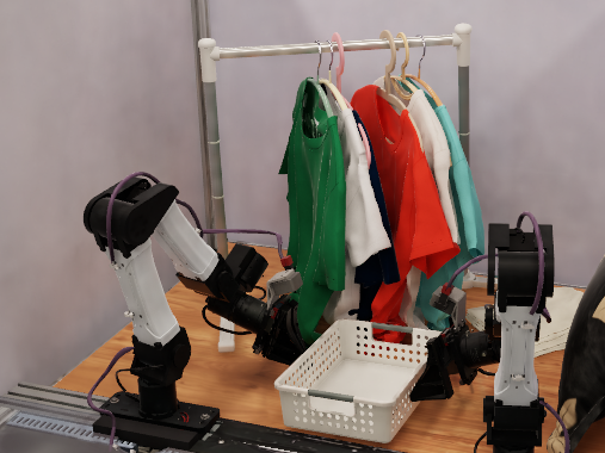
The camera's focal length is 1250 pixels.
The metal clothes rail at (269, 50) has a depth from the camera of 2.3 meters.
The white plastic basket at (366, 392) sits 2.2 meters from the camera.
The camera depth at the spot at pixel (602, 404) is 1.9 meters.
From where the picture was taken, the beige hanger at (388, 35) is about 2.3 meters away.
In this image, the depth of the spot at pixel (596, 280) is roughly 2.0 meters.
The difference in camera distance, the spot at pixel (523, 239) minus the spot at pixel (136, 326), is -0.3 meters.
